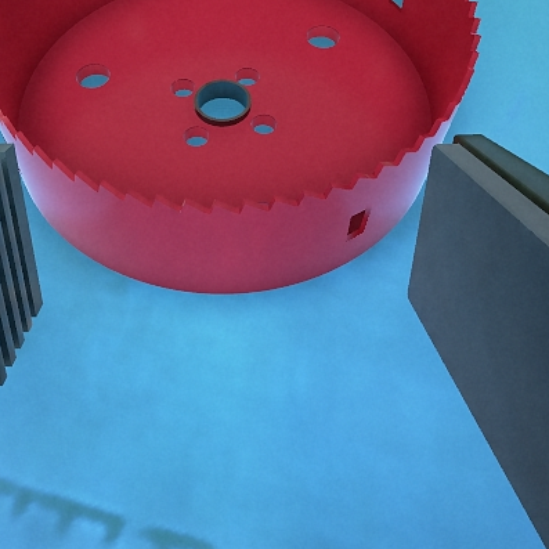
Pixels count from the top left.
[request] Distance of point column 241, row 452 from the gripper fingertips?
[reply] 60 millimetres
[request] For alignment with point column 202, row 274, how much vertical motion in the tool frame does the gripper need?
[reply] down: 30 millimetres
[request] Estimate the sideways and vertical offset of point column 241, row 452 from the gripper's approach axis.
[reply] right: 5 millimetres and down: 58 millimetres
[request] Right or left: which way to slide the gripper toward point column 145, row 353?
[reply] left
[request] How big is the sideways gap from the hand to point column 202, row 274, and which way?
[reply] left: 3 millimetres
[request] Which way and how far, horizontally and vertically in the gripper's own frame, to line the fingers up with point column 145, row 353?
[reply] left: 16 millimetres and down: 46 millimetres
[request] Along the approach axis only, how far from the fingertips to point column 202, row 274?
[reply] 43 millimetres
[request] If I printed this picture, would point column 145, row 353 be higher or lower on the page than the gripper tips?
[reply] lower
